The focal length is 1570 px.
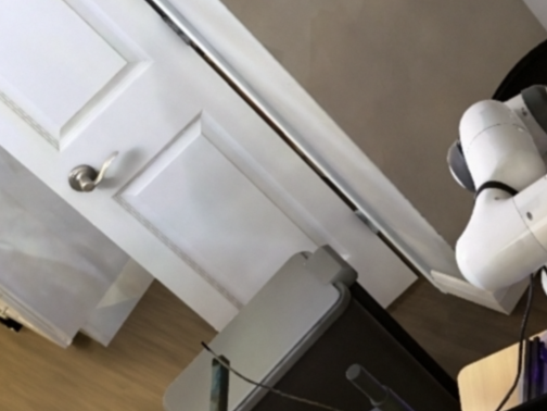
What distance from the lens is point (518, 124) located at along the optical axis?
2494 millimetres

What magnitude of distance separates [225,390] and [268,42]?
951 millimetres

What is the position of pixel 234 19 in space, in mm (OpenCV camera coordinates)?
(-78, -376, 3183)

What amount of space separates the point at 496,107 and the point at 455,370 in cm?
143.7

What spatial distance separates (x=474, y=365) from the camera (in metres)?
2.800

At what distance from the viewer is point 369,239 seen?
155.36 inches

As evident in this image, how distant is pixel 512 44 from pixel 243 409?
3.544 ft

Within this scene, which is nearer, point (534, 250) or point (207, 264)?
point (534, 250)

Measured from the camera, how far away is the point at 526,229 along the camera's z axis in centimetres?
231.3

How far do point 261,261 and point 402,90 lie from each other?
620mm

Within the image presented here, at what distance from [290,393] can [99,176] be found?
0.660 metres

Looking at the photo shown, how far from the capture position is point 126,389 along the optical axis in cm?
458.7

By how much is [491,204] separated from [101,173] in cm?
135.1

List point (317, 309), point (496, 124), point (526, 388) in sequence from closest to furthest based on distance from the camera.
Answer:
1. point (496, 124)
2. point (526, 388)
3. point (317, 309)

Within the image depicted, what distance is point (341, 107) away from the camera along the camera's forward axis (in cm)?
339.4

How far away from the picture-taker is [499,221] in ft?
7.662

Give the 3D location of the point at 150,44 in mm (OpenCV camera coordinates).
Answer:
(-271, -355, 3465)

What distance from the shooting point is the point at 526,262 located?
2.330 metres

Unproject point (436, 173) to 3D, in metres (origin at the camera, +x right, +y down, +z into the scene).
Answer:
(0.373, -0.073, 3.607)

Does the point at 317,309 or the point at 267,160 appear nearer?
the point at 317,309

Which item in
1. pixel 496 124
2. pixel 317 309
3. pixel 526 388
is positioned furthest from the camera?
pixel 317 309

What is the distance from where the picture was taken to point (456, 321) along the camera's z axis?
3945 mm
